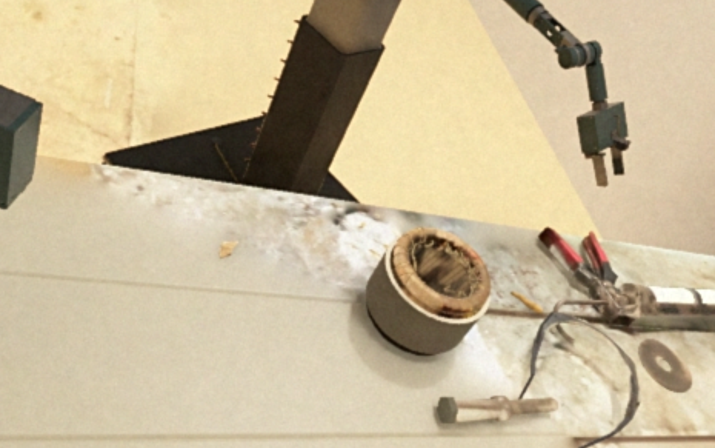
the brown hollow cylinder seen at <394, 304> distance from lens:
78 cm
far object the caulking gun seen at <649, 297> vs point <334, 57>:
point <334, 57>
lens-to-point <445, 247> distance:
85 cm
direct distance the brown hollow cylinder seen at <394, 304>–the brown metal rod seen at <497, 408>:
17 cm
dist the caulking gun seen at <649, 297> to the clear safety glasses seen at <625, 377>:
16 cm
line length point <237, 160> to point <445, 247>:
108 cm
point <237, 160>/the clear safety glasses seen at <625, 377> closer to camera:
the clear safety glasses seen at <625, 377>
point <680, 313> vs the brown metal rod seen at <497, 408> nearer:
the brown metal rod seen at <497, 408>
